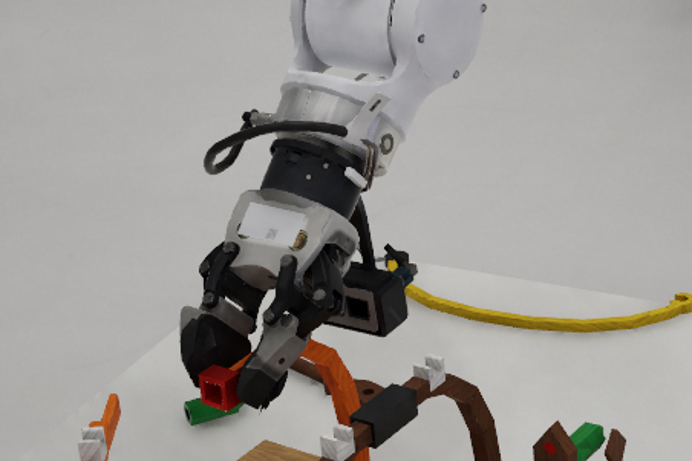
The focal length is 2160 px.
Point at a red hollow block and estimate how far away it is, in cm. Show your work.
Pixel: (213, 385)
Endpoints: (218, 366), (221, 410)
Size in the image = √((221 - 218)² + (410 - 366)²) = 44 px
Real size ≈ 2.6 cm
Distance from the camera = focal length · real size / size in the image = 2160 · 2.6 / 44 = 127.6 cm
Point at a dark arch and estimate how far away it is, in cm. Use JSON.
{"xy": [484, 437], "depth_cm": 130.5}
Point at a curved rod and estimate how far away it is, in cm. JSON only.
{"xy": [651, 317], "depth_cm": 162.9}
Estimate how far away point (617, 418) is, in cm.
151.4
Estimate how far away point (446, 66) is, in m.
1.289
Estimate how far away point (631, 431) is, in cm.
149.8
